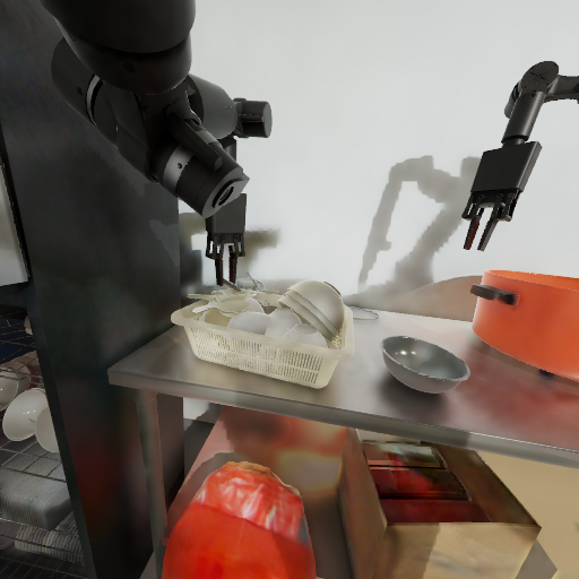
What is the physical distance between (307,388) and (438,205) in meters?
0.81

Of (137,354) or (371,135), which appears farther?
(371,135)

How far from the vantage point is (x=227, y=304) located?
48.4cm

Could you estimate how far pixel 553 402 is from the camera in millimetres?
455

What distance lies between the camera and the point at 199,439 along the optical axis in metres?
1.11

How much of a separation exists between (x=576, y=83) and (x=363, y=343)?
2.420ft

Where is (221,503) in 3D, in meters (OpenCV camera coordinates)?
(-0.191, 0.598, 0.605)

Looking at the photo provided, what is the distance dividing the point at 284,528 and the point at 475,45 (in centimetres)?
153.2

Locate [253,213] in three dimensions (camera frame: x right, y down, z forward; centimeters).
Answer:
(-14.7, -31.5, 89.6)

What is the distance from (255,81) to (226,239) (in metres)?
0.67

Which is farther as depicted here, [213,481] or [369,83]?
[369,83]

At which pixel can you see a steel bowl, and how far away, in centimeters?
[400,360], 53.8 centimeters

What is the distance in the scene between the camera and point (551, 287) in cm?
50.4

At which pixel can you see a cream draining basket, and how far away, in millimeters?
(186,313), 481 millimeters

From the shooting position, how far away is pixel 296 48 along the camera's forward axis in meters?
0.74

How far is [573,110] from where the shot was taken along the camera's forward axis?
0.69m

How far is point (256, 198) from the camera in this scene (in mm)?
880

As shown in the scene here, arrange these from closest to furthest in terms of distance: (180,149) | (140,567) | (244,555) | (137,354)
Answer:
1. (180,149)
2. (137,354)
3. (244,555)
4. (140,567)

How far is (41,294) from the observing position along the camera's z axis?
31.3 cm
